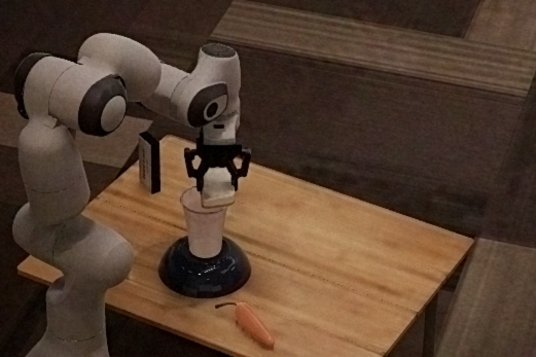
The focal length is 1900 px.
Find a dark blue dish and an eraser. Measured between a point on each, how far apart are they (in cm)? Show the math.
Dark blue dish: at (215, 274), depth: about 399.4 cm
Eraser: at (152, 146), depth: about 422.2 cm
Gap across the image: about 31.1 cm
Depth gap = 422.2 - 399.4 = 22.8 cm
Straight-line distance = sqrt(gap across the image^2 + depth gap^2) = sqrt(31.1^2 + 22.8^2) = 38.6 cm
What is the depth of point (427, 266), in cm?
412.8
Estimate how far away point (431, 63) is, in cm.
580.9
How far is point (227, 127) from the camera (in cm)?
378.6
